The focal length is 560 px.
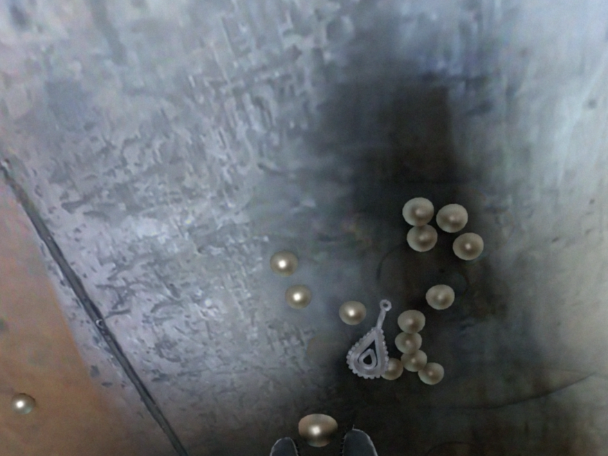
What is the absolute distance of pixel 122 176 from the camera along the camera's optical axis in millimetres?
121

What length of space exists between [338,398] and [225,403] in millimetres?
32

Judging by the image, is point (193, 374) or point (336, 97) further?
point (193, 374)

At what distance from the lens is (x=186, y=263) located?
133mm

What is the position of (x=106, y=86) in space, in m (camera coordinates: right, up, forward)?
(-0.039, 0.028, 0.110)

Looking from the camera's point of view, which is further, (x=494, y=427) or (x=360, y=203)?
(x=494, y=427)

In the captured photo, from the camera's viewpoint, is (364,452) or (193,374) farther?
(193,374)

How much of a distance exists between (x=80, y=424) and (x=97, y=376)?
0.90 inches

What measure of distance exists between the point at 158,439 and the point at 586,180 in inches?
5.38

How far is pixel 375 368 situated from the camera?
0.144 metres

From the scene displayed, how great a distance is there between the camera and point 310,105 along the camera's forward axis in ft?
0.364

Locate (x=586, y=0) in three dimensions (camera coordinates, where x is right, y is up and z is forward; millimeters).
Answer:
(50, 40, 99)

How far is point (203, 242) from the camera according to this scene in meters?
0.129

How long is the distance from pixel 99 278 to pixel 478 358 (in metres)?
0.099

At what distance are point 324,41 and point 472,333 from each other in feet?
0.269

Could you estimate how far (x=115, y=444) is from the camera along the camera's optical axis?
170mm

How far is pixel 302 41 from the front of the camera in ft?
0.342

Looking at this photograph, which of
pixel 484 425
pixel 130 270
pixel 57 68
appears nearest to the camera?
pixel 57 68

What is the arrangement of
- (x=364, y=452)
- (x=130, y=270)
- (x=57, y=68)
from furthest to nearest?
1. (x=130, y=270)
2. (x=57, y=68)
3. (x=364, y=452)

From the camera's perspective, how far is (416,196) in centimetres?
12.1

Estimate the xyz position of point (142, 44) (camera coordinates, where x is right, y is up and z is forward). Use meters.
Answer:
(-0.030, 0.034, 0.105)

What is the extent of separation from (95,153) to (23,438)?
104 millimetres

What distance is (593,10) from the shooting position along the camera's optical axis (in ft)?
0.328
